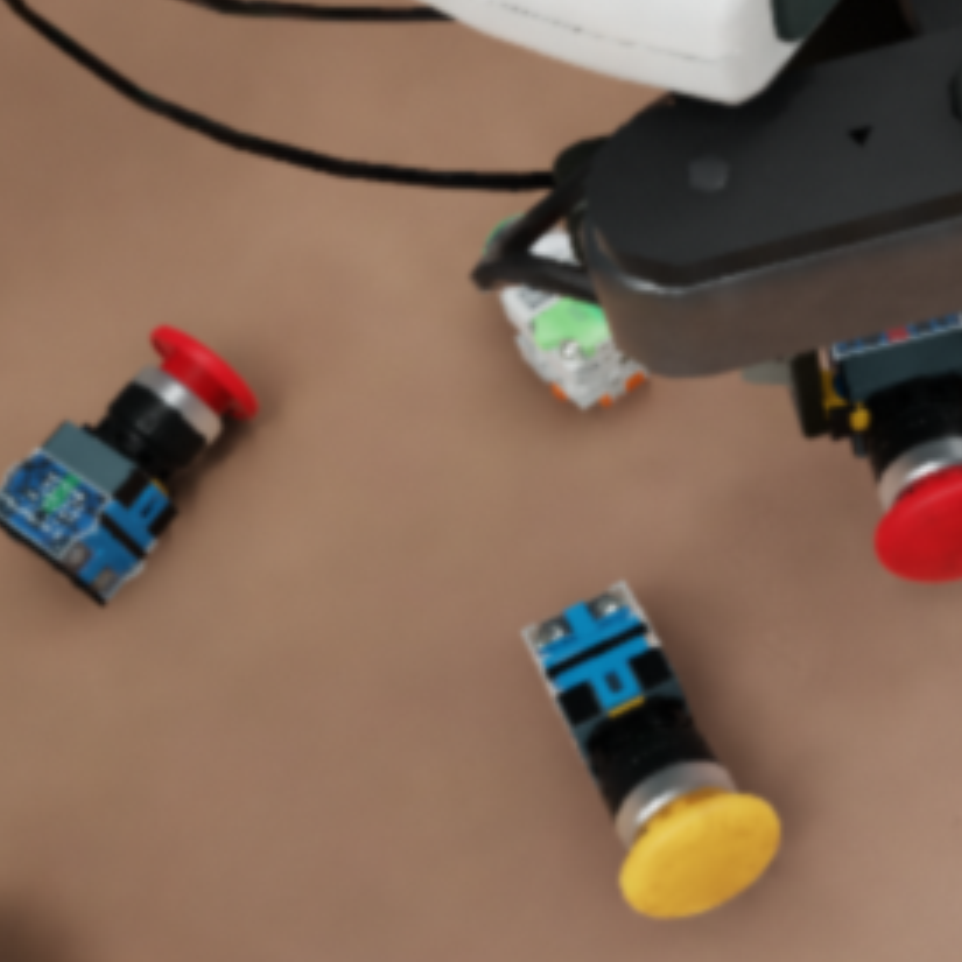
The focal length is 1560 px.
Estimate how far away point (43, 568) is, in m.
0.473
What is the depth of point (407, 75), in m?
0.558
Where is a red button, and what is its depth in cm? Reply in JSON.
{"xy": [82, 474], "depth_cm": 45.0}
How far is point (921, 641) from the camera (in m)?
0.413
